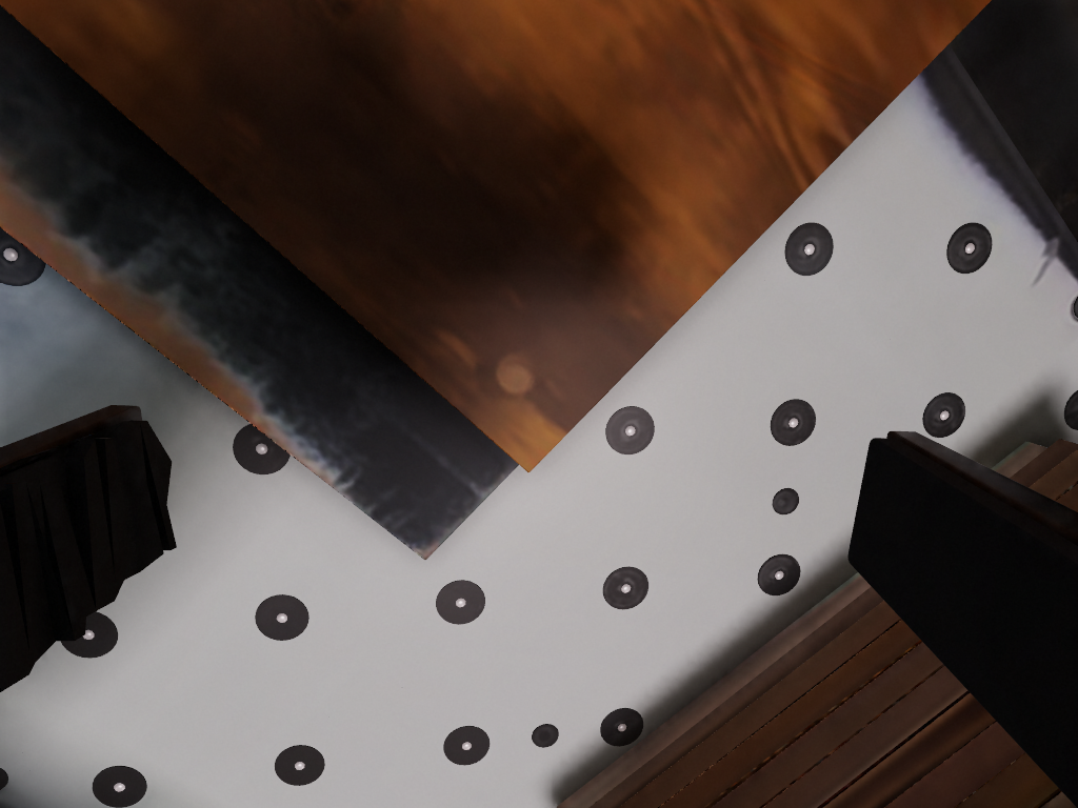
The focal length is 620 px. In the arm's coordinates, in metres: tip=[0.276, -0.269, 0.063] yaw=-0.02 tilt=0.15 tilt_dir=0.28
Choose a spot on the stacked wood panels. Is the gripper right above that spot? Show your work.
Stacked wood panels: pixel (860, 641)
Spot straight below the gripper: (472, 348)
Gap right in the image ≈ 0.155 m
Gap up in the image ≈ -0.113 m
Image right, in the arm's axes = (cos(yaw), sin(yaw)) = (cos(-0.02), sin(-0.02)) = (1.000, -0.020)
Image up, in the arm's axes = (-sin(yaw), cos(yaw)) = (0.020, 1.000)
Move = gap right * image right + gap up * image up = 0.155 * (1.000, -0.020) + (-0.113) * (0.020, 1.000) = (0.153, -0.116) m
Goal = tip + move = (0.276, -0.269) + (0.153, -0.116) = (0.429, -0.385) m
Distance to move = sqrt(0.153^2 + (-0.116)^2) = 0.192 m
Lined up (within 0.02 m)? 0.192 >= 0.02, so no
